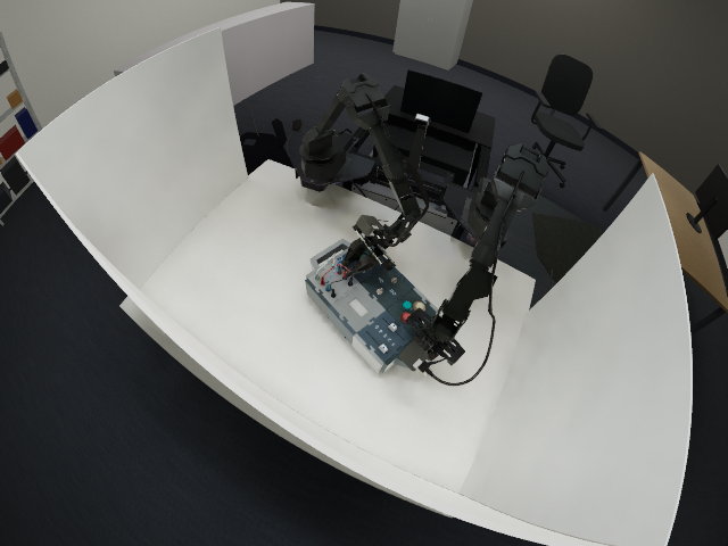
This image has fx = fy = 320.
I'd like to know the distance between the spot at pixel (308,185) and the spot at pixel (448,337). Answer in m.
0.682
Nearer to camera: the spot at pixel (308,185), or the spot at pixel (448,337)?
spot at pixel (448,337)
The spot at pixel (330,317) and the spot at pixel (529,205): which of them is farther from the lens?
spot at pixel (330,317)
